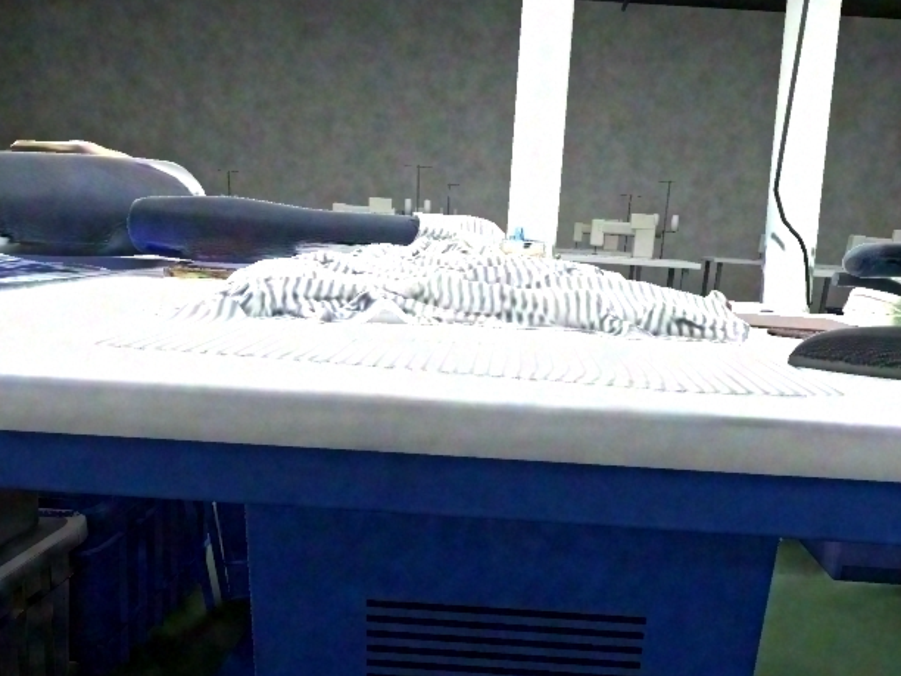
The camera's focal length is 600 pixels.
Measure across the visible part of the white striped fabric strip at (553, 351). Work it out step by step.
Real size: about 61.8 cm
Edge pixels: (162, 321), (799, 370)
Size in the image = sqrt((799 - 162)^2 + (370 - 321)^2) = 639 px
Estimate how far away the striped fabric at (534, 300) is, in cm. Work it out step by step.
Real size: about 61.0 cm
Edge pixels: (223, 285), (731, 311)
Size in the image = sqrt((731 - 223)^2 + (311 - 285)^2) = 509 px
Distance from the camera = focal length * real size / size in the image = 600 * 61.0 / 509 = 71.9 cm
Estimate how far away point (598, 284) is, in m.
0.742
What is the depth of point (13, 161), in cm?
96.2
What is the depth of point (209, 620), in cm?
136.2
